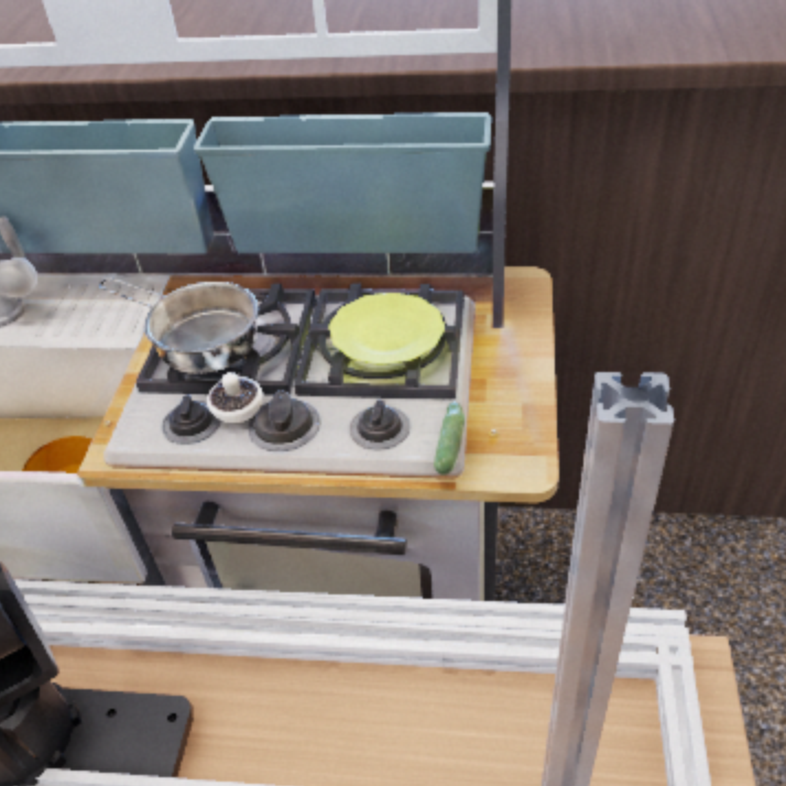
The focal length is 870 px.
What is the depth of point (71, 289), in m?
0.888
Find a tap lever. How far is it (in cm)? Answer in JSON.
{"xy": [20, 269], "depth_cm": 82.0}
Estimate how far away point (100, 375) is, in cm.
84.6
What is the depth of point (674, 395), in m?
1.122
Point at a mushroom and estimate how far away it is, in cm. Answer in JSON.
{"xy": [238, 390], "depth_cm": 70.5}
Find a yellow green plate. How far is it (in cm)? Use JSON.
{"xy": [395, 326], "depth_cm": 75.0}
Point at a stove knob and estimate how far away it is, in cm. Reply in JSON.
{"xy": [289, 426], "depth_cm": 69.1}
